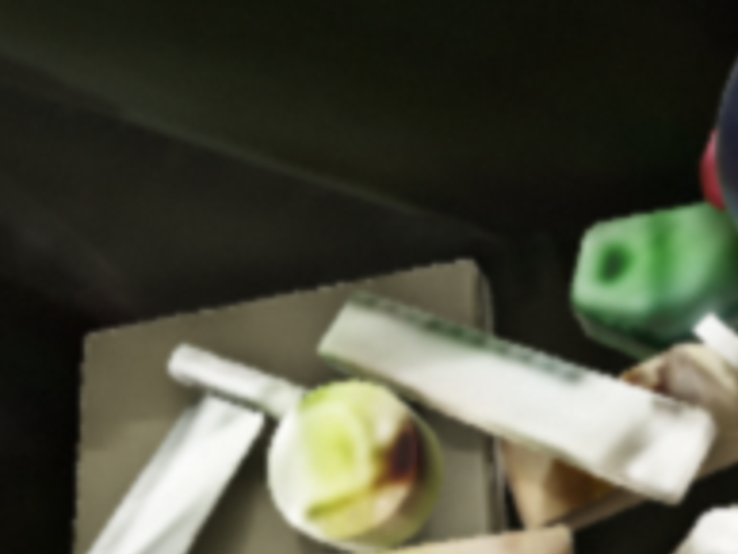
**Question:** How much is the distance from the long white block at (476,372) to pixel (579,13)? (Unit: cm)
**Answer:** Roughly 6.5cm in a straight line.

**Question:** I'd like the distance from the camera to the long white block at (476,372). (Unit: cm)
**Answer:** About 20.5cm from the camera.

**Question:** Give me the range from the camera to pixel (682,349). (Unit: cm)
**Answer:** Around 19.8cm.

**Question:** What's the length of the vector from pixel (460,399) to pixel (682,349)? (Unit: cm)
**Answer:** The distance is about 4.1cm.

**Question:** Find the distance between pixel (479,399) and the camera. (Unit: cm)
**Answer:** The camera is 20.1cm from pixel (479,399).

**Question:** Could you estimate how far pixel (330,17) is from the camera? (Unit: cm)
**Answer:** Looks like 18.6cm.

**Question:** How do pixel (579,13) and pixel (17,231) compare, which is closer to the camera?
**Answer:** It looks like pixel (579,13) is nearer.

